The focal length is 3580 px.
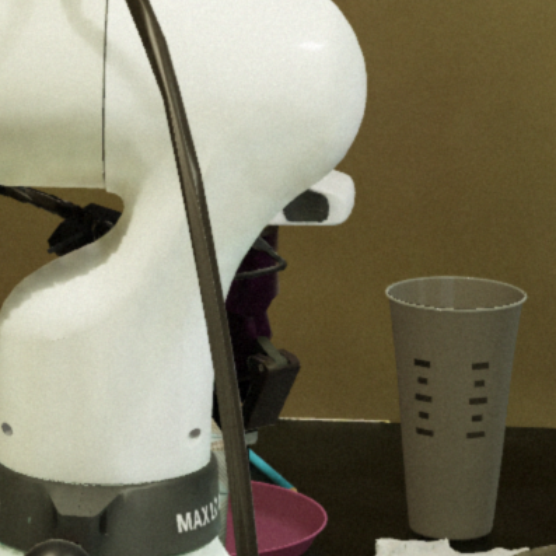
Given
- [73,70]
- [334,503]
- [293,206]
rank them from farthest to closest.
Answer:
[334,503] → [293,206] → [73,70]

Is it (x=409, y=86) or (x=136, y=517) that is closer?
(x=136, y=517)

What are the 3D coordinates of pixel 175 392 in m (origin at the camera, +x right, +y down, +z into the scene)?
(-0.051, 0.057, 1.783)

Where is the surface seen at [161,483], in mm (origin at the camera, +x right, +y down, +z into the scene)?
(-58, 103, 1787)

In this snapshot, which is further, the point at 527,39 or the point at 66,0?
the point at 527,39

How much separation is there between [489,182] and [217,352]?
1.242 m

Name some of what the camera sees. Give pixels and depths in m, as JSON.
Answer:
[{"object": "plastic cup", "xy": [465, 425], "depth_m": 2.486}]

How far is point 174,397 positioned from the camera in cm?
178.3

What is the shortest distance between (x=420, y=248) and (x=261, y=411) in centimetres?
44.5

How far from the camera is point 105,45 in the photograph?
1.739 m

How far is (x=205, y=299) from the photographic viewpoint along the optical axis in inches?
61.36

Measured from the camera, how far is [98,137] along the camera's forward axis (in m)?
1.743

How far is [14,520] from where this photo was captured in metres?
1.787

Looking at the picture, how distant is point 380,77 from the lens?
275.9cm

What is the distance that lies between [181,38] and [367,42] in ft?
3.361

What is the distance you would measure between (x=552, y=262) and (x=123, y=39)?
3.586ft

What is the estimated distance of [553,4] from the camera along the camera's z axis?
2738mm

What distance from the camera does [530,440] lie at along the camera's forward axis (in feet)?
9.104
